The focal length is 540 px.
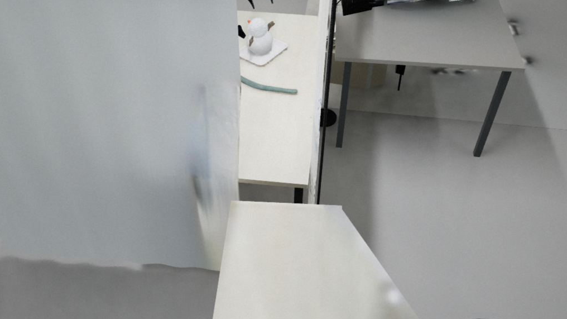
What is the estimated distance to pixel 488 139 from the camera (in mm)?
3674

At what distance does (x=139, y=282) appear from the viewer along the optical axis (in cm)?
286.3

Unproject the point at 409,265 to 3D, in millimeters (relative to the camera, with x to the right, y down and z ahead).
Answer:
(687, 573, 2959)

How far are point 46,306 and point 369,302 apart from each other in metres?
1.73

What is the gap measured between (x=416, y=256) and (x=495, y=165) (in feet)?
3.11

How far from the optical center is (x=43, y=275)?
2.89 metres

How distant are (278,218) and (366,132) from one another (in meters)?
1.65

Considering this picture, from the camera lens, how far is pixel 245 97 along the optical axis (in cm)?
279.1

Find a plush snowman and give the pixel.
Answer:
(258,44)

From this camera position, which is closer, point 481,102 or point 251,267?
point 251,267

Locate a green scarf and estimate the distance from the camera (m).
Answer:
(262,87), 2.822 m

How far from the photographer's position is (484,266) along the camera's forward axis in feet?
9.70

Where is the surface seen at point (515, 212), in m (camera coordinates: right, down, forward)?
(1.375, 0.314, 3.227)

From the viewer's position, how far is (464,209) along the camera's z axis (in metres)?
3.24

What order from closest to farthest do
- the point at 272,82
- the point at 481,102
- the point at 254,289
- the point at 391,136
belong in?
the point at 254,289 < the point at 272,82 < the point at 391,136 < the point at 481,102

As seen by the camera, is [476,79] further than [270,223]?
Yes

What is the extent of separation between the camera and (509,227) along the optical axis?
3.15 m

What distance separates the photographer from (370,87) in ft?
13.33

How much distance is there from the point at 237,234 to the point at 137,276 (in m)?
0.98
